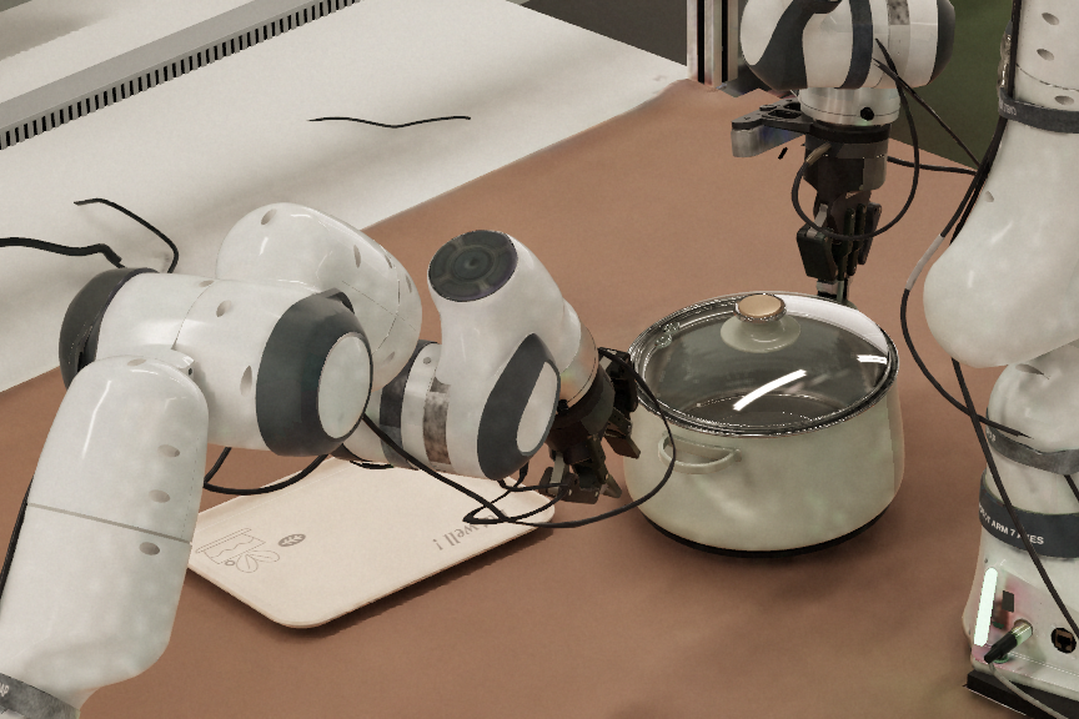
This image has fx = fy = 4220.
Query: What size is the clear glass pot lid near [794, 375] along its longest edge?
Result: About 0.23 metres.
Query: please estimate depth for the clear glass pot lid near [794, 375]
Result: About 3.64 metres.
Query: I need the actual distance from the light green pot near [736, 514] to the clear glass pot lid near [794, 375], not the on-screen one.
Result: About 0.13 metres.
